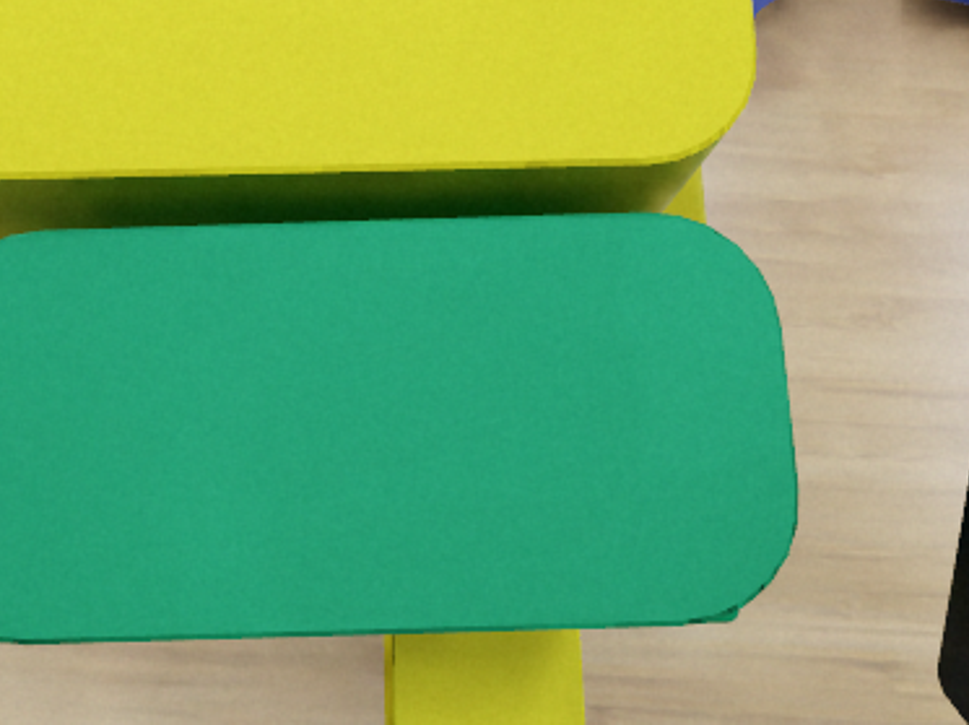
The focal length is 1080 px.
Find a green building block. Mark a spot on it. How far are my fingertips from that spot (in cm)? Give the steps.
Where the fingertips would meet: pixel (361, 483), depth ≈ 8.8 cm
Green building block: pixel (261, 497), depth ≈ 7.2 cm
Forward = object depth - fingertip depth = 7.2 - 8.8 = -1.6 cm
Right of the fingertips ≈ -0.6 cm
Down from the fingertips ≈ -0.2 cm
Straight-line distance = √(forward² + right² + down²) = √((-1.6)² + (-0.6)² + (-0.2)²) = 1.7 cm
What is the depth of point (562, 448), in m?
0.072
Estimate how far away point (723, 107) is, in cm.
7.7
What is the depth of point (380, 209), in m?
0.086
